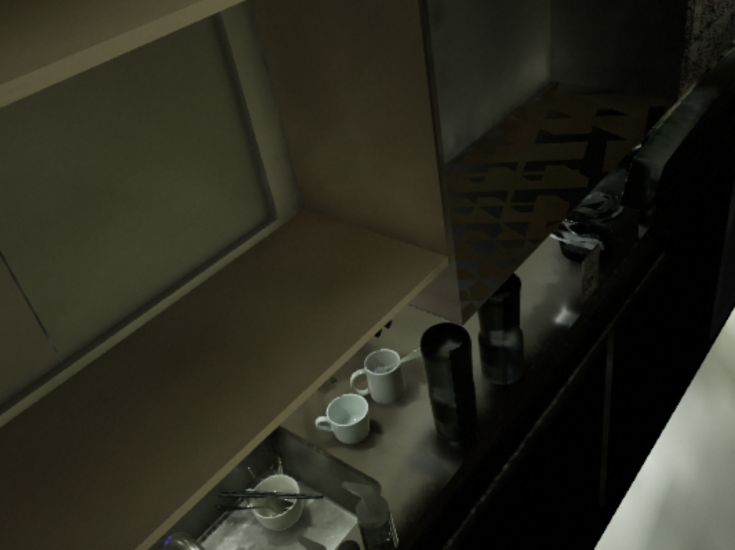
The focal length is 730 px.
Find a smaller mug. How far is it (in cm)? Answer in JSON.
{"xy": [346, 416], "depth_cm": 159.2}
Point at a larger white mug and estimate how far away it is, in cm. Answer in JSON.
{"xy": [378, 383], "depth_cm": 158.6}
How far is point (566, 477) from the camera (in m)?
1.89
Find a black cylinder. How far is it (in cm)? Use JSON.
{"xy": [443, 353], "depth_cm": 136.3}
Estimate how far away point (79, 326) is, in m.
0.97
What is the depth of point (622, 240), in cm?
199.7
